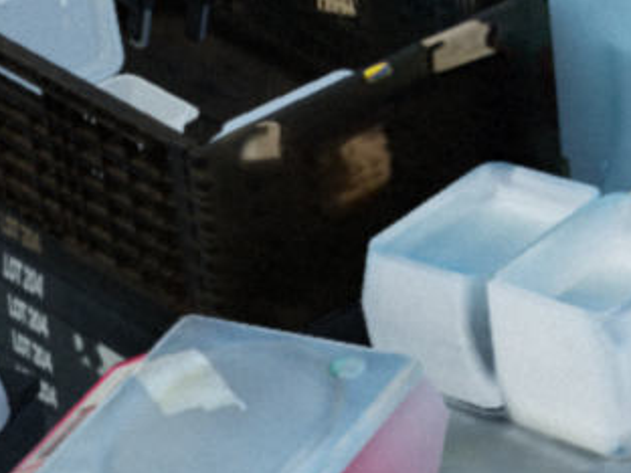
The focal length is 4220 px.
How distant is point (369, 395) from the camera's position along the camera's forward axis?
3352 millimetres

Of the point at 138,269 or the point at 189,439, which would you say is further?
the point at 138,269

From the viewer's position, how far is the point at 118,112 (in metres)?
3.58

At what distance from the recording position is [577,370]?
340.2 centimetres

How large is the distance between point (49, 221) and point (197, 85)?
33.2 centimetres

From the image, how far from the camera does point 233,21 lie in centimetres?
409.9

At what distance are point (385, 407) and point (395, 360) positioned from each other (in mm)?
60

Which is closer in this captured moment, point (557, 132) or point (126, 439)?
point (126, 439)

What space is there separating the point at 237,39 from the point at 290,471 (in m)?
0.92

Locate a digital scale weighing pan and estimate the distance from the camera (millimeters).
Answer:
(253,425), 3338 millimeters

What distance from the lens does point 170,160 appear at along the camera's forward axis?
11.595 ft

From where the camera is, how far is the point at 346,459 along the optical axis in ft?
10.81

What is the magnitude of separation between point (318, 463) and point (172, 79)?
0.86m

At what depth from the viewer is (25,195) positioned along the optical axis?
3777 millimetres

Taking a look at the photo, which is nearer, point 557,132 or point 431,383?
point 431,383

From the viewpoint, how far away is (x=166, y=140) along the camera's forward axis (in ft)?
11.57

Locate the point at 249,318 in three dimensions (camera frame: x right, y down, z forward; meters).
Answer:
(-0.056, 0.070, 3.606)

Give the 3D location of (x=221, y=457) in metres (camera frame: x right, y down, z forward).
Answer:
(-0.074, 0.173, 3.303)
